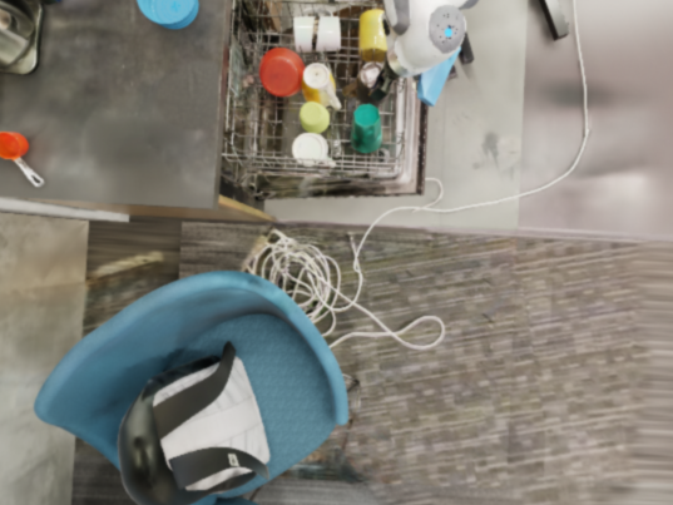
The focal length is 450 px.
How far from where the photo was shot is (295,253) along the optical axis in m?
1.784

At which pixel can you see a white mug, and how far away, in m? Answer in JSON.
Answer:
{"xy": [316, 25], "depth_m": 1.109}

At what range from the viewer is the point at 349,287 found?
1797 millimetres

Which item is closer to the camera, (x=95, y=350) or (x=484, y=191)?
(x=95, y=350)

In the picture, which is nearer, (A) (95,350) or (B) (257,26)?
(A) (95,350)

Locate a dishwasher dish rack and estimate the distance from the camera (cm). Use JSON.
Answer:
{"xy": [245, 77], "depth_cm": 119.6}

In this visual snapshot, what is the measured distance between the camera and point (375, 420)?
70.89 inches

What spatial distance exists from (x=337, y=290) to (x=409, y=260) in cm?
31.1

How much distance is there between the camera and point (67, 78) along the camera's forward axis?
957 millimetres

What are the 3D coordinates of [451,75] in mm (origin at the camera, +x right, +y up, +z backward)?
(452, 692, -1707)

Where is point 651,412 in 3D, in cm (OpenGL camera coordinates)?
(126.4, -64.4, -175.8)

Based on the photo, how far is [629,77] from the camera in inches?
68.57

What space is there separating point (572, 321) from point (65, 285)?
1964 millimetres

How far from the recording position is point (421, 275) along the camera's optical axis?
1.784 m

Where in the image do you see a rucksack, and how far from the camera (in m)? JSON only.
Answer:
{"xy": [191, 427], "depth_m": 1.096}

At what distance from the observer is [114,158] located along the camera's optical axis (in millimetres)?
955

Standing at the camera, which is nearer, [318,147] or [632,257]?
[318,147]

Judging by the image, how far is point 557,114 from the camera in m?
1.757

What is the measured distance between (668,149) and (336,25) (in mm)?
1495

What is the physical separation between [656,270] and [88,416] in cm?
204.2
